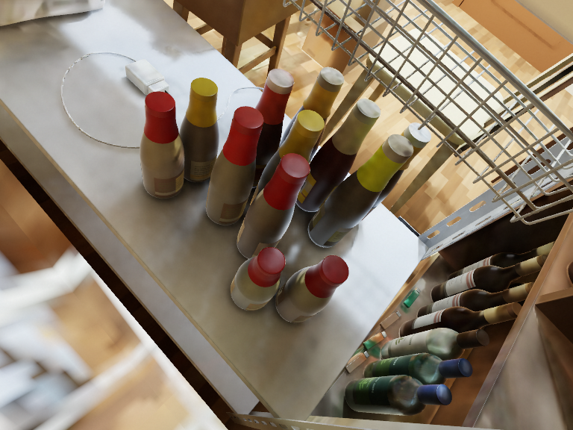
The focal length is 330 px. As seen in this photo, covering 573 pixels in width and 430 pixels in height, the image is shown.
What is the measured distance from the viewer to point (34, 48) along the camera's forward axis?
564 millimetres

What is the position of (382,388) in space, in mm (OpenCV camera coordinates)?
(195, 354, 672)

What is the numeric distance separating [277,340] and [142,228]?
245mm

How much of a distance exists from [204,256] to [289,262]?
0.127 metres

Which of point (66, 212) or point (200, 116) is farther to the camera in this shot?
point (66, 212)

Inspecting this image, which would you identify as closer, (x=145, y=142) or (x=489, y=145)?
(x=145, y=142)

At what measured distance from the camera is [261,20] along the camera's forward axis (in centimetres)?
77.6

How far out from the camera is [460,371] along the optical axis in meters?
0.591

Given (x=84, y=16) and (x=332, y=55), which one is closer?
(x=84, y=16)

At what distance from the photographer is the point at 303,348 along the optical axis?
1.493 ft

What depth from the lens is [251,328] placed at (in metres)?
0.448

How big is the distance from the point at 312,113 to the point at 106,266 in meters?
0.717

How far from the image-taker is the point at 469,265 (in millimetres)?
1057

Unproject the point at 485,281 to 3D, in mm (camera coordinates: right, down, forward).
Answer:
(514, 173, 852)

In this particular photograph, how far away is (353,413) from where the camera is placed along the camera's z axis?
801 mm

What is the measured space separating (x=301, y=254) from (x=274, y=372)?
0.175m

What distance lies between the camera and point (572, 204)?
0.771 metres
